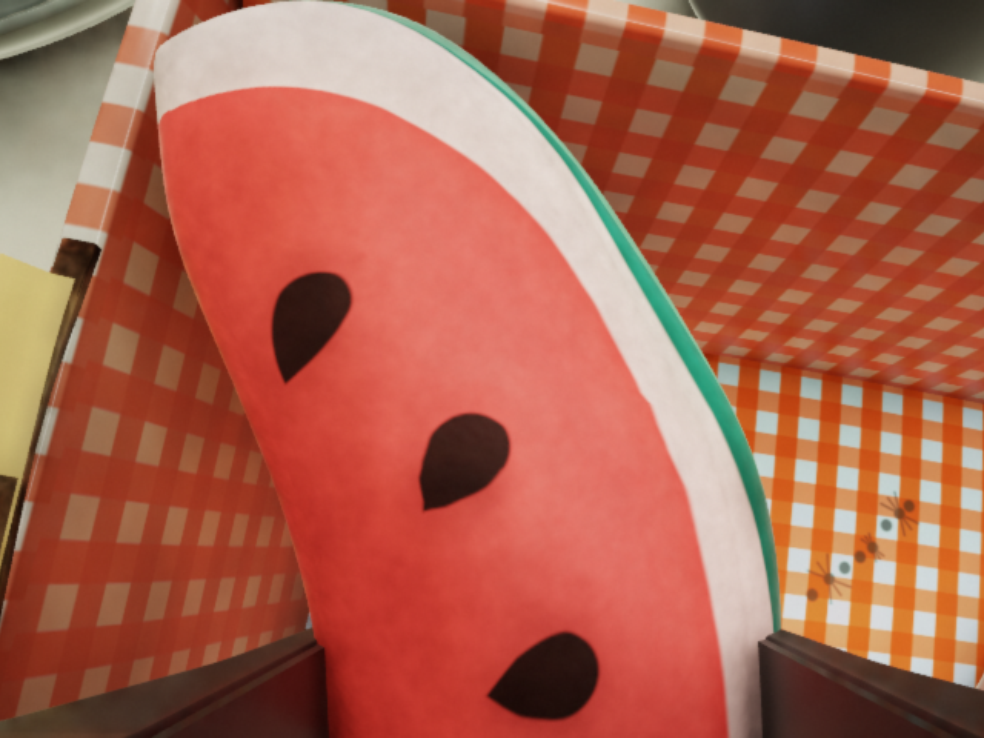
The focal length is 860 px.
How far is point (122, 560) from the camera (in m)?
0.112
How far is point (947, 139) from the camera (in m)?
0.124
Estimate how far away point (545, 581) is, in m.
0.080
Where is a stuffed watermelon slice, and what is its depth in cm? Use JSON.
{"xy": [532, 515], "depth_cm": 8.0}
